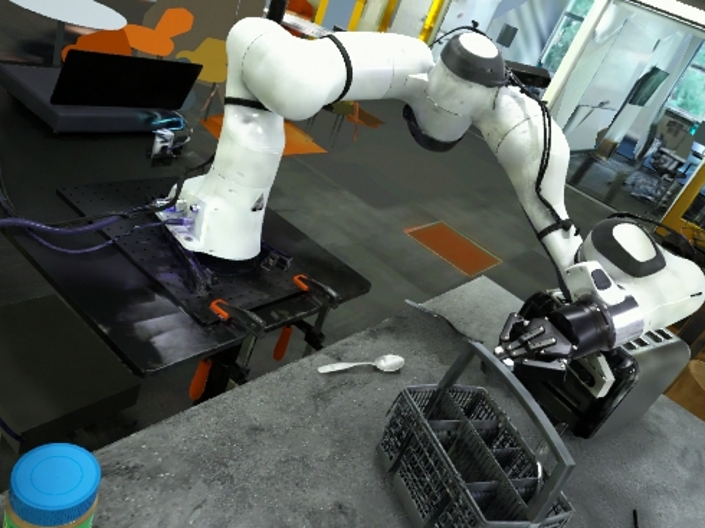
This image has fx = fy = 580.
**For my lab report, what is the width of the open laptop at <118, 79> (m)? Leave out the unit.**
0.189

**How far into the scene is the open laptop at <118, 79>, counting from the camera (m)? Leave out the unit.**
1.344

**Estimate how far the open laptop at <118, 79> lies from the silver spoon at <392, 360> in the physical scene. (in m) Leave out the unit.**
0.911

